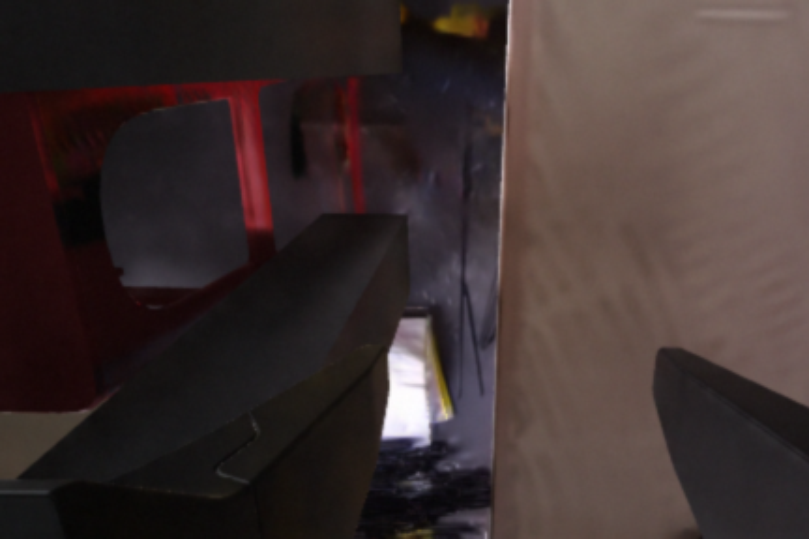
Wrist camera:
What vertical jog, in the gripper's own frame, puts the fingertips in line with point x=201, y=32?
=> up 71 mm
If the end effector wanted to touch point x=27, y=42, how should it shift along each of its own axes?
=> left 139 mm, then up 63 mm, then forward 77 mm
distance from fingertips to point x=287, y=341?
=> about 429 mm
Which side of the fingers is point x=201, y=32 on, and how far over?
=> left 138 mm
Distance from the jaw tips to point x=201, y=32 along the approach axis?
=> about 184 mm
